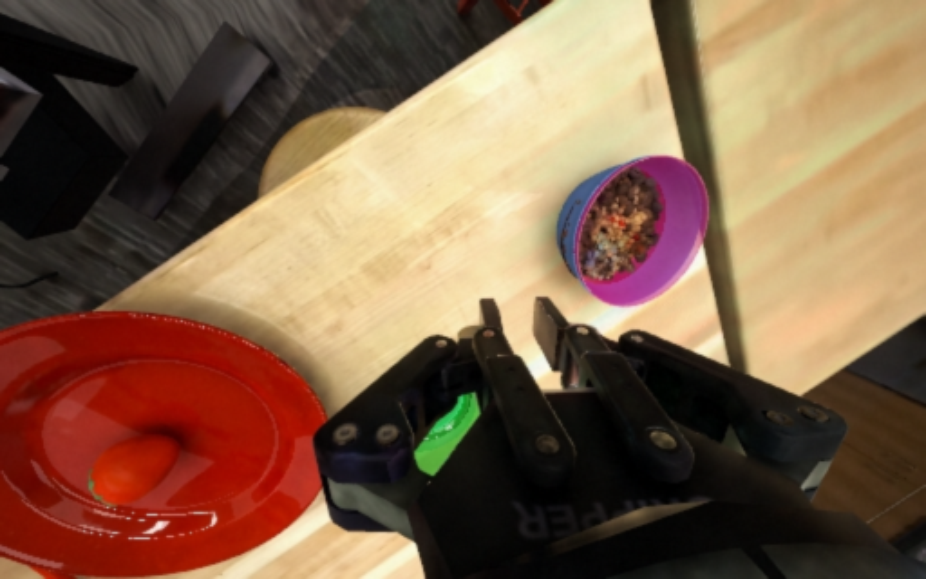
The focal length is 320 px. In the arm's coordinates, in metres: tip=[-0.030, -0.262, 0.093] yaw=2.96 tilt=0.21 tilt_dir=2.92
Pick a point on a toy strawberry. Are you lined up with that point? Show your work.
Toy strawberry: pixel (122, 465)
Going straight down, the gripper lands at: (458, 254)
Error right in the picture ≈ -0.256 m
Error up in the picture ≈ -0.123 m
Picture right, in the arm's axes = (cos(yaw), sin(yaw)) = (cos(2.96), sin(2.96)) = (-0.984, 0.181)
Picture up, in the arm's axes = (-sin(yaw), cos(yaw)) = (-0.181, -0.984)
Move = error right · picture right + error up · picture up = -0.256 · (-0.984, 0.181) + (-0.123) · (-0.181, -0.984) = (0.274, 0.075) m
Goal = tip + move = (-0.030, -0.262) + (0.274, 0.075) = (0.244, -0.187) m
Distance to move = √(0.274² + 0.075²) = 0.284 m
Lined up (within 0.02 m)? 0.284 ≥ 0.02, so no
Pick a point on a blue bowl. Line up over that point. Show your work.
Blue bowl: pixel (583, 194)
Going straight down, the gripper lands at: (458, 254)
Error right in the picture ≈ 0.094 m
Error up in the picture ≈ 0.050 m
Picture right, in the arm's axes = (cos(yaw), sin(yaw)) = (cos(2.96), sin(2.96)) = (-0.984, 0.181)
Picture up, in the arm's axes = (-sin(yaw), cos(yaw)) = (-0.181, -0.984)
Move = error right · picture right + error up · picture up = 0.094 · (-0.984, 0.181) + 0.050 · (-0.181, -0.984) = (-0.102, -0.032) m
Goal = tip + move = (-0.030, -0.262) + (-0.102, -0.032) = (-0.132, -0.294) m
Distance to move = √((-0.102)² + (-0.032)²) = 0.107 m
Already lined up (within 0.02 m)? 0.107 ≥ 0.02, so no
